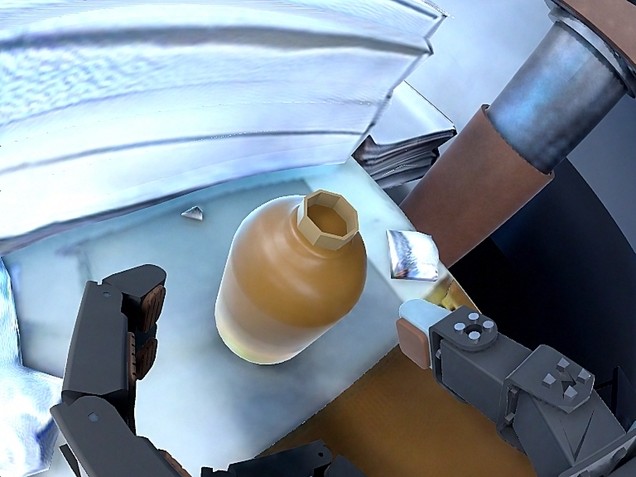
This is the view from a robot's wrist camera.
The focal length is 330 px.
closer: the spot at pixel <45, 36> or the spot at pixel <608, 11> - The spot at pixel <45, 36>
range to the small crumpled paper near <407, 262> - 29.2 cm
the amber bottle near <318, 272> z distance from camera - 12.9 cm
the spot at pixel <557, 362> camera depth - 7.1 cm
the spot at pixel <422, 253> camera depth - 29.5 cm
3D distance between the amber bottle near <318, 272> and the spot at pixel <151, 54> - 13.2 cm
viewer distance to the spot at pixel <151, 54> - 12.7 cm
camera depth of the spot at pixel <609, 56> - 22.0 cm
